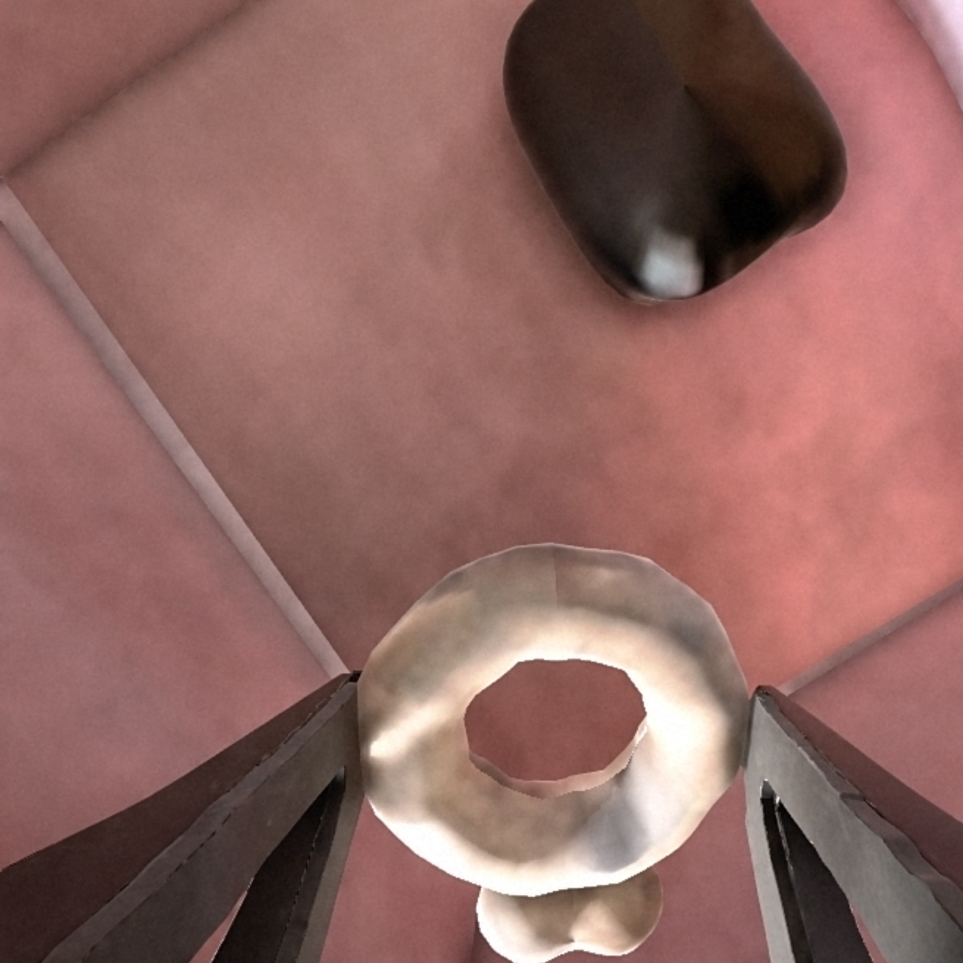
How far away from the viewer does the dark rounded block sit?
5.9 inches

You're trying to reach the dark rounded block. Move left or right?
right

